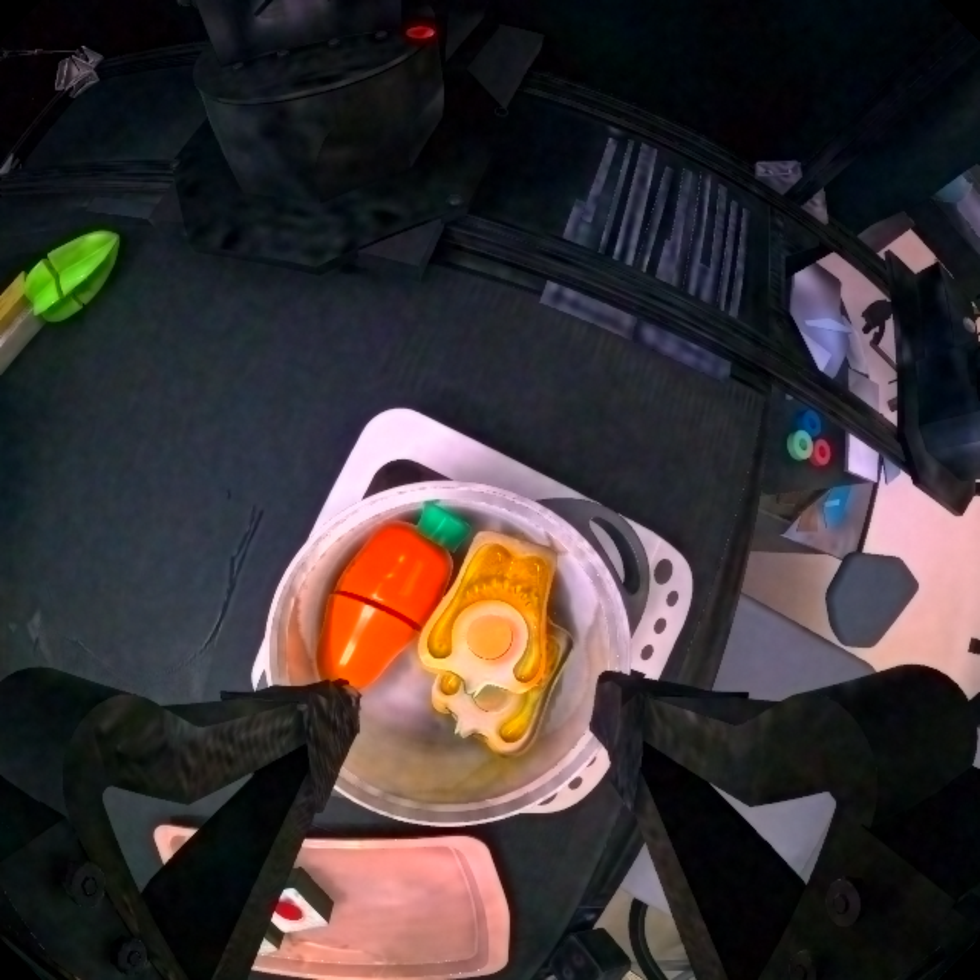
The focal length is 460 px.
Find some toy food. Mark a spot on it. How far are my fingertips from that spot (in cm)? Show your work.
Where the fingertips would meet: at (475, 710), depth: about 9.8 cm
Toy food: at (504, 578), depth: about 16.2 cm
Forward = object depth - fingertip depth = 16.2 - 9.8 = 6.4 cm
Right of the fingertips: about 0.9 cm
Down from the fingertips: about -2.0 cm
Distance = sqrt(forward^2 + right^2 + down^2) = sqrt(6.4^2 + 0.9^2 + (-2.0)^2) = 6.8 cm
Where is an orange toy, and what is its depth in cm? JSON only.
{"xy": [356, 645], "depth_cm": 14.8}
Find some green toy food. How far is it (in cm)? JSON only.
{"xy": [81, 267], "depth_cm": 18.3}
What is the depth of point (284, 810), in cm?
6.0
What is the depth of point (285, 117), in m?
0.137
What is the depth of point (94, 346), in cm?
21.0
